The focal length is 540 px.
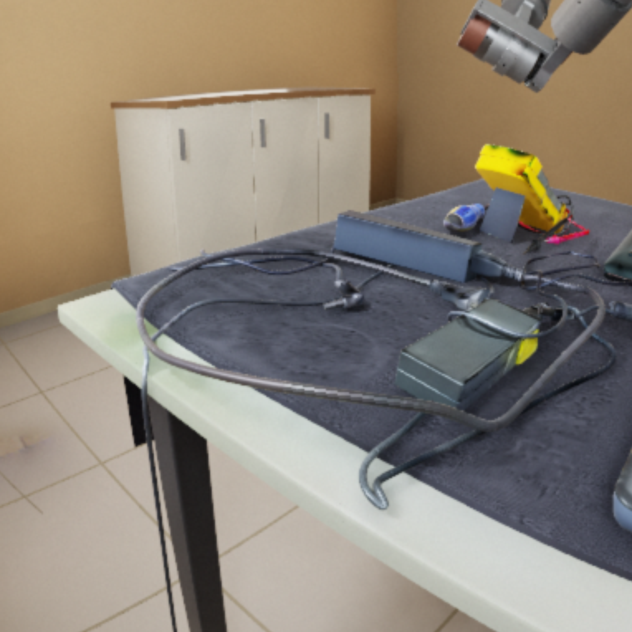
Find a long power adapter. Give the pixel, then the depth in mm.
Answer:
[444, 255], 484 mm

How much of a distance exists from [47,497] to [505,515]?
1.26 m

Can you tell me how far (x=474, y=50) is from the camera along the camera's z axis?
716 mm

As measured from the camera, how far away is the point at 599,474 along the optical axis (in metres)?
0.25

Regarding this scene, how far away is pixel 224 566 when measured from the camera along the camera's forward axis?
105.8 centimetres

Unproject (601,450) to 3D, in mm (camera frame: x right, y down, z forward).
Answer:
(159, 75, 268)

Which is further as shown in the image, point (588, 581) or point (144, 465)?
point (144, 465)

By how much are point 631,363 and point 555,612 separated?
8.93 inches

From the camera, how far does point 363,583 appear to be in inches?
40.68

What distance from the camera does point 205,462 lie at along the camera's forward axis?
0.52 meters

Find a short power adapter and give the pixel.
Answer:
(459, 376)

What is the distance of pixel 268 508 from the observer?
1.23 meters

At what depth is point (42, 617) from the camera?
871 mm

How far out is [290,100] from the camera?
2.22 metres

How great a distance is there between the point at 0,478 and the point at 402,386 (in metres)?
1.31

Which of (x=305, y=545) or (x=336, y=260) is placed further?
(x=305, y=545)

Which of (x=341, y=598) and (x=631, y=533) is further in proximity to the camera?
(x=341, y=598)

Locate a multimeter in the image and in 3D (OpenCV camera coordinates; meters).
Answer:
[528,184], at (0.232, -0.137, 0.546)

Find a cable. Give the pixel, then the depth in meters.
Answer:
(351, 298), 0.423 meters

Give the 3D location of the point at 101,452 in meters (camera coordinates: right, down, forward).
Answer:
(-0.572, 0.380, 1.365)

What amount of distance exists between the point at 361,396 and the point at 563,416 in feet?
0.45
